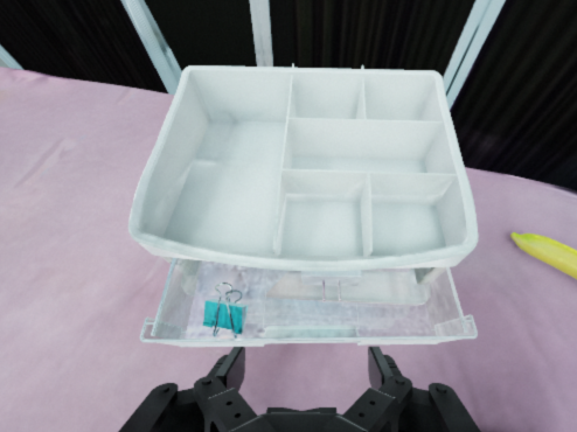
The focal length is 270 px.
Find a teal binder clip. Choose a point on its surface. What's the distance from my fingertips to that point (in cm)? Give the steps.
Where the fingertips would meet: at (307, 357), depth ~ 18.4 cm
Teal binder clip: at (221, 316), depth ~ 20.5 cm
Forward = object depth - fingertip depth = 20.5 - 18.4 = 2.1 cm
Right of the fingertips ~ -6.7 cm
Down from the fingertips ~ -1.8 cm
Distance = sqrt(forward**2 + right**2 + down**2) = sqrt(2.1**2 + (-6.7)**2 + (-1.8)**2) = 7.2 cm
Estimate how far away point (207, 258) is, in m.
0.155
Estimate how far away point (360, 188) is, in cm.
19.0
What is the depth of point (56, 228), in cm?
40.4
